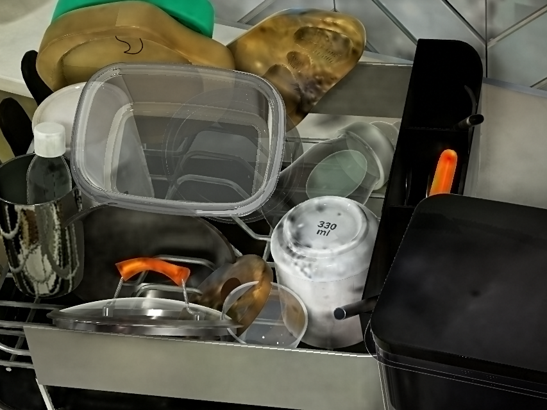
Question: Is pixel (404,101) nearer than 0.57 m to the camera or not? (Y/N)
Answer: N

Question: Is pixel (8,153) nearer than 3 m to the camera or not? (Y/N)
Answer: Y

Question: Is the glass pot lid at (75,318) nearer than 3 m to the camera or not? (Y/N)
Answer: Y

